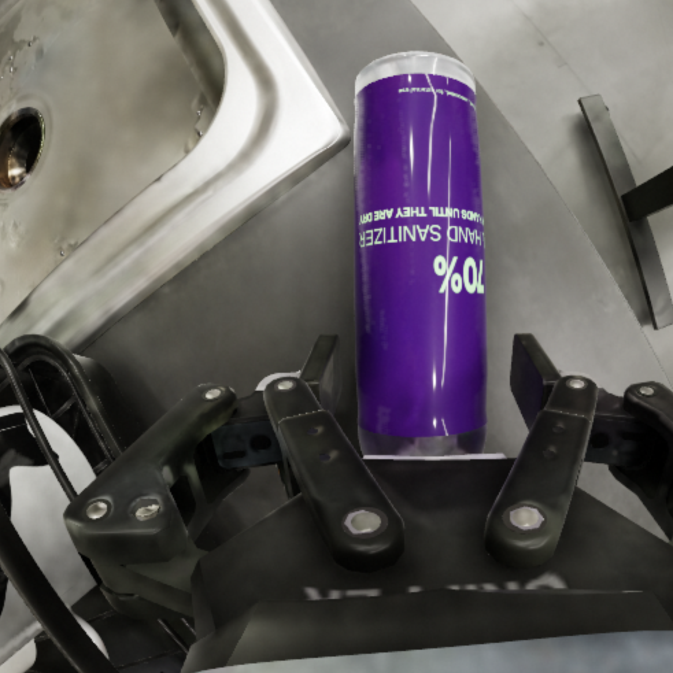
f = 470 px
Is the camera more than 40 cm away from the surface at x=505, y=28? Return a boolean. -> true
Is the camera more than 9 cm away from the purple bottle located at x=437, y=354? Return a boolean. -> true
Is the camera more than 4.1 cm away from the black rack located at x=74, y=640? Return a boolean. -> true
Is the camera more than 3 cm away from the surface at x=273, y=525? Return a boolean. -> true
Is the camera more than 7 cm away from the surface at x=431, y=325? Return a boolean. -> true
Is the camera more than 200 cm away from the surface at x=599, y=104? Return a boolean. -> false
